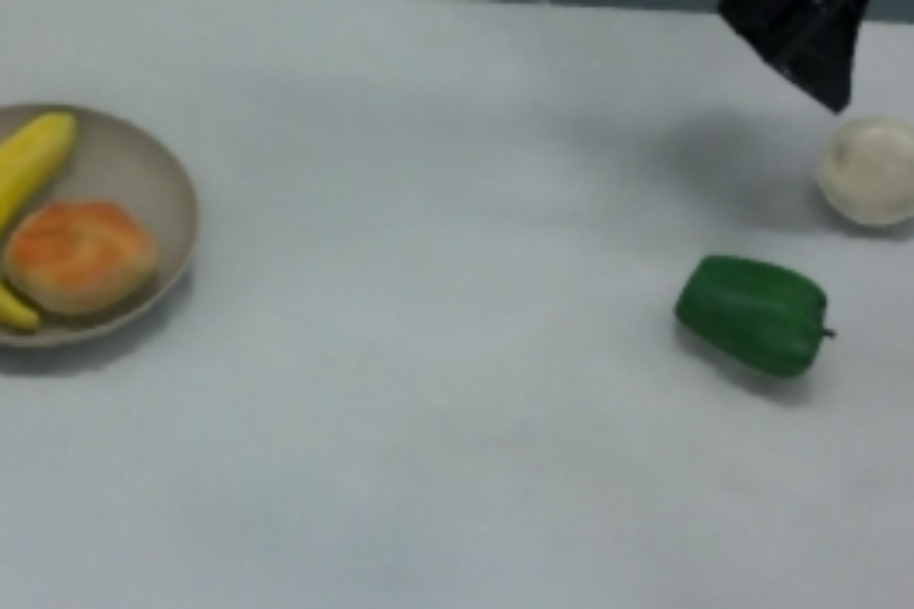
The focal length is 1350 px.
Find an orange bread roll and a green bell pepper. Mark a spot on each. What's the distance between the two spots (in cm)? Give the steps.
Orange bread roll: pixel (78, 274), depth ≈ 88.1 cm
Green bell pepper: pixel (789, 330), depth ≈ 88.9 cm
Offset in the image plane ≈ 46.9 cm
Depth offset = 88.9 − 88.1 = 0.8 cm
Total distance = √(offset in the image plane² + depth offset²) = √(46.9² + 0.8²) = 46.9 cm
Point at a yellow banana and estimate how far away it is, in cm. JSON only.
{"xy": [47, 134], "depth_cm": 96.8}
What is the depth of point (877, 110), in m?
1.13
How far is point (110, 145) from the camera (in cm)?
100.6
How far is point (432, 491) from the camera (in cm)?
84.9
